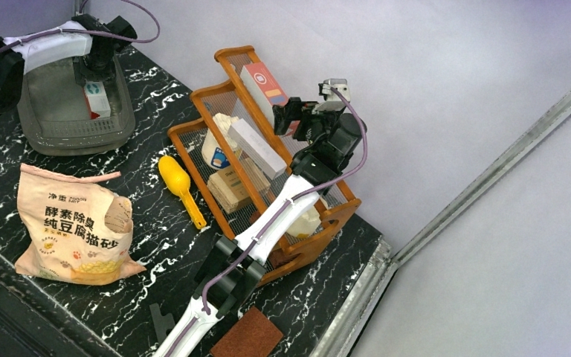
What's the depth of the pale grey box at x=255, y=152 in this frame? -> Approx. 1.28 m.
Find the distance between the point at x=99, y=88 and the camera. -> Approx. 1.39 m.
Which is further off, the yellow scoop at x=178, y=179 or the point at x=549, y=262? -> The yellow scoop at x=178, y=179.
Give me the direct distance from the yellow scoop at x=178, y=179 to the point at x=536, y=172. -> Approx. 0.82 m.
